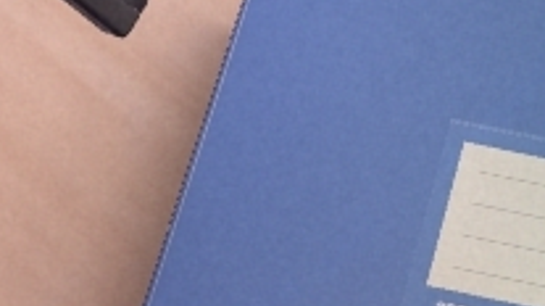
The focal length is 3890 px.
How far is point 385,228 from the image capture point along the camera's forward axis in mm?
1030

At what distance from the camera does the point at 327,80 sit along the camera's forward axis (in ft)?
3.498

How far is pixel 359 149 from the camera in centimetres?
104.9

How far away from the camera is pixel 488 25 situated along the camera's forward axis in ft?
3.558

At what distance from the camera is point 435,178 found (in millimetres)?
1043

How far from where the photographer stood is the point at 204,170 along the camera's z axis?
1.041m

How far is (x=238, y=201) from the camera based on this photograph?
1034 millimetres

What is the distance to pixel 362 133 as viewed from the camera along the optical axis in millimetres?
1053

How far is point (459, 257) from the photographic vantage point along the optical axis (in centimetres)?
102.4
